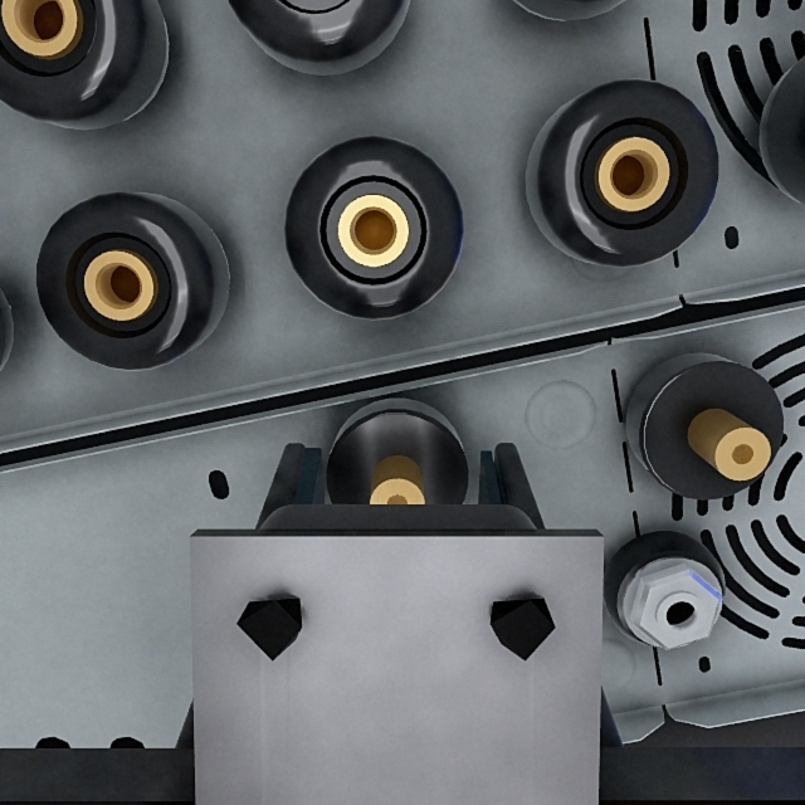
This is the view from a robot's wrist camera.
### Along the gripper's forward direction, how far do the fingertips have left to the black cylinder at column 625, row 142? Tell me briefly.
9 mm or so.

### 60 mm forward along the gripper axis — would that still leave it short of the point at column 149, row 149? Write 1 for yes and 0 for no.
0

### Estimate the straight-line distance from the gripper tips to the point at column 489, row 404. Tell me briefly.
43 mm in a straight line.

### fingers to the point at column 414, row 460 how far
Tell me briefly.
20 mm, roughly.

